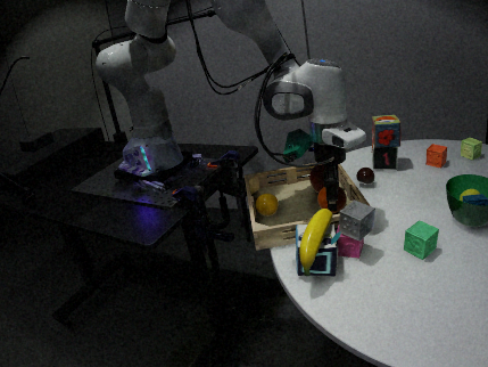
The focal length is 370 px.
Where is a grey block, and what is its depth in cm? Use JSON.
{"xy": [358, 227], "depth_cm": 70.6}
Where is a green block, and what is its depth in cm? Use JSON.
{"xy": [418, 244], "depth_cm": 70.8}
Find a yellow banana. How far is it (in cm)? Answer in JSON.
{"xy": [311, 235], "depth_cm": 66.9}
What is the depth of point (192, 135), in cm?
227.7
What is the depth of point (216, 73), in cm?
203.3
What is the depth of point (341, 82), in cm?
73.2
